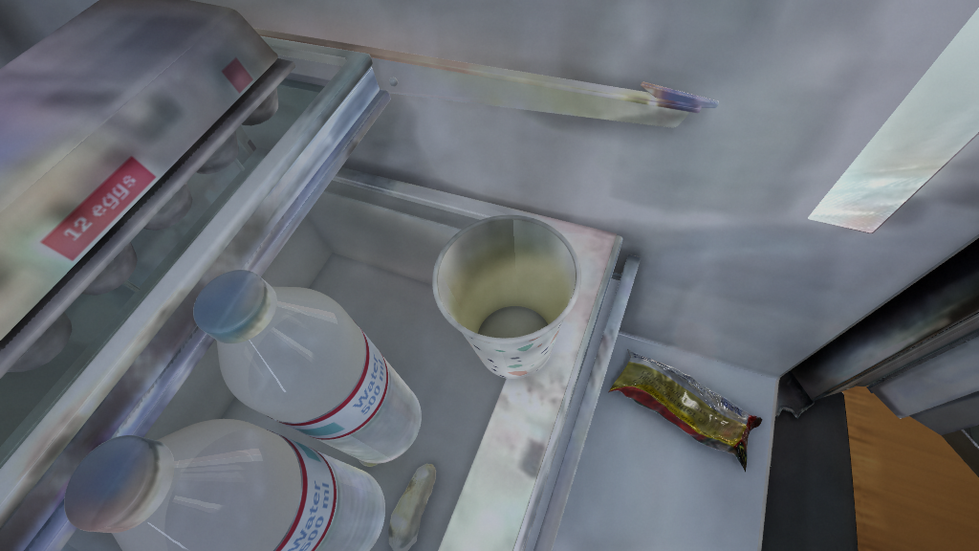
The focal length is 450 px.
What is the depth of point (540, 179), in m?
0.396
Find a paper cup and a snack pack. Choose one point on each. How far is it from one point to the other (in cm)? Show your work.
Paper cup: pixel (483, 274), depth ≈ 33.9 cm
Snack pack: pixel (698, 400), depth ≈ 49.4 cm
Gap in the image plane ≈ 27.1 cm
Depth gap = 49.4 - 33.9 = 15.5 cm
Total distance = √(gap in the image plane² + depth gap²) = √(27.1² + 15.5²) = 31.2 cm
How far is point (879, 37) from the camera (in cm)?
22.0
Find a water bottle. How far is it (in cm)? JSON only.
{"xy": [313, 365], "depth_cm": 19.8}
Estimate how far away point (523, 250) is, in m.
0.322
